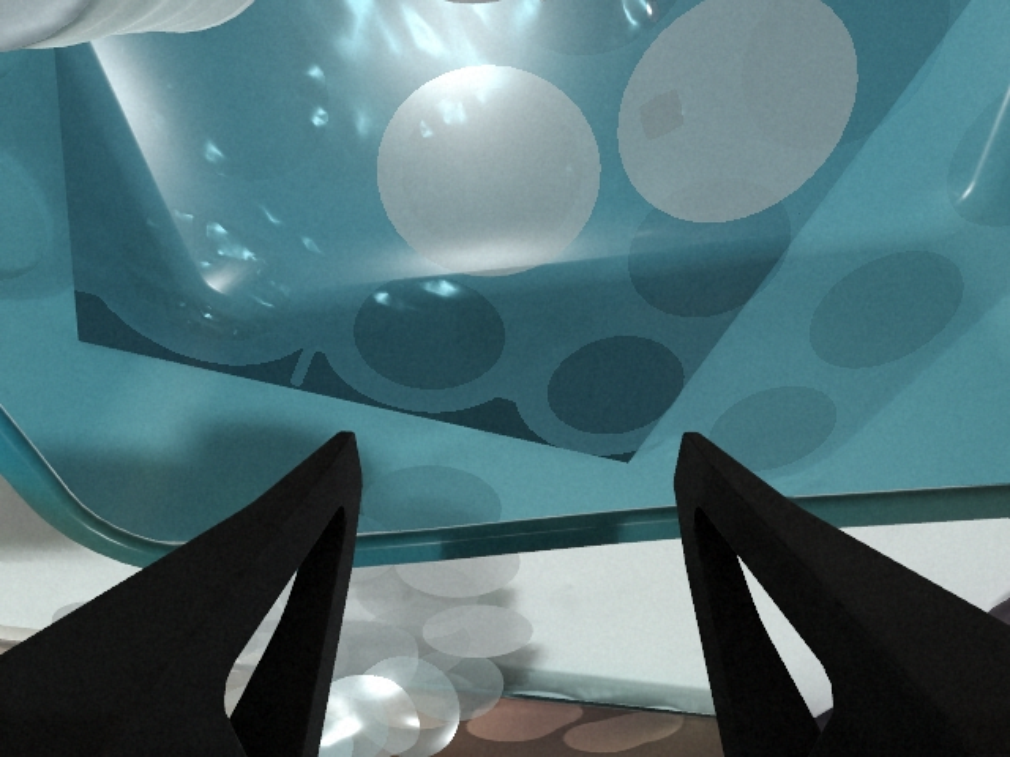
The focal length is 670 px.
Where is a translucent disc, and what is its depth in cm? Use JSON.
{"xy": [723, 125], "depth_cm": 17.8}
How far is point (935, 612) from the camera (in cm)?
7.1
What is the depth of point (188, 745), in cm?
6.8
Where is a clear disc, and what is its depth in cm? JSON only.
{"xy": [430, 587], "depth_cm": 33.2}
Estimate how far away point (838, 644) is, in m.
0.07
